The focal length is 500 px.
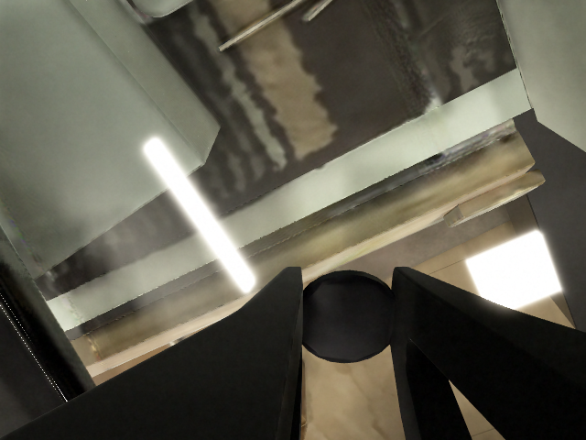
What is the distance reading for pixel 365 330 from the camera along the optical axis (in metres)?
0.093

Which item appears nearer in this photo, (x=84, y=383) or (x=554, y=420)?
(x=554, y=420)

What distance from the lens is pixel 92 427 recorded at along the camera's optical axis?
3.0 cm

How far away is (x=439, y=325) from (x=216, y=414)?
41mm

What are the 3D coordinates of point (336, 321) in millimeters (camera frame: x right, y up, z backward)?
(8, -19, -92)

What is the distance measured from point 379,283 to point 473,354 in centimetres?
3.5

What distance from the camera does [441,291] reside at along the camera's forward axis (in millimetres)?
70

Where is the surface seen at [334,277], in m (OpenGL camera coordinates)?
(0.007, -0.010, -0.089)

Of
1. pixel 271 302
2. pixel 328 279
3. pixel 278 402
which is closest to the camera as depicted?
pixel 278 402

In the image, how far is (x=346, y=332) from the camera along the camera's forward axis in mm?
93

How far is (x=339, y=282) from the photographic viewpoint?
0.292 ft

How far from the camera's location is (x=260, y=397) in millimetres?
35

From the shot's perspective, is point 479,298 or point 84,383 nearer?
point 479,298

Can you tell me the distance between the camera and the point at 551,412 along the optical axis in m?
0.040

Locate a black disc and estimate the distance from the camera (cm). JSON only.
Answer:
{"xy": [352, 321], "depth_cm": 9.2}

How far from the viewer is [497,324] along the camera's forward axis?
53 millimetres
